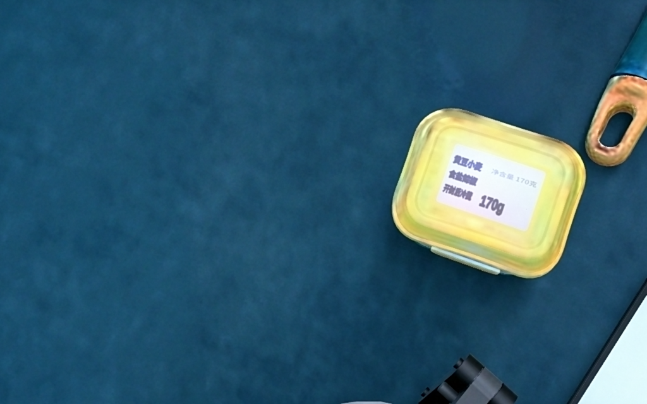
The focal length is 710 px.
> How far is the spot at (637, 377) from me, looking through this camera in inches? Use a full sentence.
The camera's distance to the spot at (637, 377) comes out to 15.6 inches.
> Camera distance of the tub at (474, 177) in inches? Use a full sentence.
The camera is separated from the tub at (474, 177) by 14.1 inches.
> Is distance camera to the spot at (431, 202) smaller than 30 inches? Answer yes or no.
yes
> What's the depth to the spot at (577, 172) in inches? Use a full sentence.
From the lens, the spot at (577, 172) is about 14.0 inches away.
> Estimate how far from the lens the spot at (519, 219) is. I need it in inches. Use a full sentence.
The spot at (519, 219) appears at a camera distance of 13.8 inches.
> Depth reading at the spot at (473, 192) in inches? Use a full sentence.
The spot at (473, 192) lies at roughly 14.1 inches from the camera.
